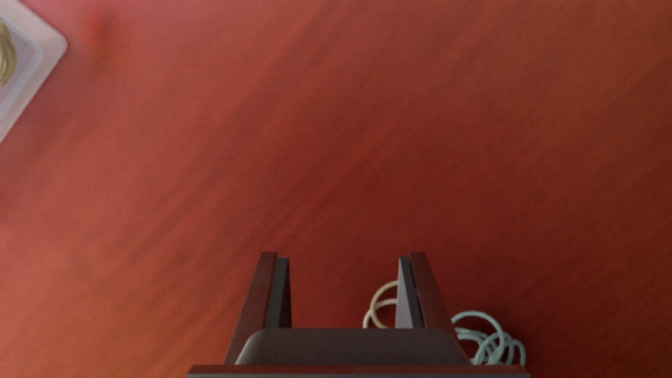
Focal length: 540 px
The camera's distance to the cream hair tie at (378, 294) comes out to 7.2 inches.
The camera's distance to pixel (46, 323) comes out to 7.6 inches.
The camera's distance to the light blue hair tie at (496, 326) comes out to 7.3 inches.
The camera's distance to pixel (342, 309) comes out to 7.5 inches.
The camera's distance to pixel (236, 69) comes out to 6.2 inches.
